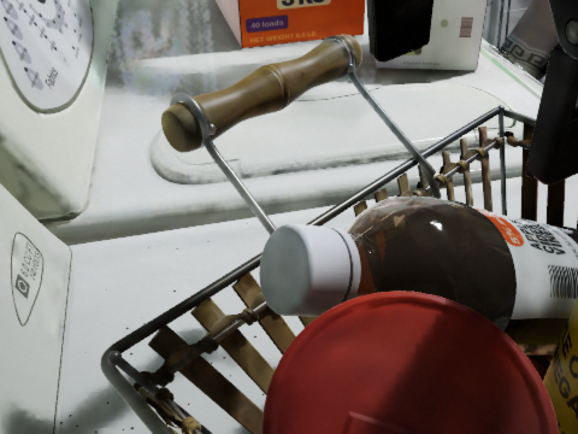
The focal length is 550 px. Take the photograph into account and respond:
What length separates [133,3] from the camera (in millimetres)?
785

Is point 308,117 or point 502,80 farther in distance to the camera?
point 502,80

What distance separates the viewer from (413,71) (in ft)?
1.920

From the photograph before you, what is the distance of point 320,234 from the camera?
0.175 metres

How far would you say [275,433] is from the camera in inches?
4.83

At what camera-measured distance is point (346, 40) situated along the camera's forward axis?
26.9cm

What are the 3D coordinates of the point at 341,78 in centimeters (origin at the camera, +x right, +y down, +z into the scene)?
(2.7, -7.0, 27.9)

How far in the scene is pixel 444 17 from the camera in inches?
21.71

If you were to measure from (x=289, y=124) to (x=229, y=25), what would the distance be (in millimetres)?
291

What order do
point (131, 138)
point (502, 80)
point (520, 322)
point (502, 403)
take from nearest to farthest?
point (502, 403)
point (520, 322)
point (131, 138)
point (502, 80)

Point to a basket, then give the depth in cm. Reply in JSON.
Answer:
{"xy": [307, 74], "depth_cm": 25.5}

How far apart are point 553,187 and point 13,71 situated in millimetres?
366

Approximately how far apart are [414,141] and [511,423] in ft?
1.170

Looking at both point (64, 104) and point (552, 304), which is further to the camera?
point (64, 104)

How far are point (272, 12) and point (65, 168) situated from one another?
328 millimetres

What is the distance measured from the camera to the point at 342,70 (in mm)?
268

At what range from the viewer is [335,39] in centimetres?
26.9

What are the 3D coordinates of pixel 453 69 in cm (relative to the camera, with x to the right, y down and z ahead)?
(17.5, -15.7, 58.3)
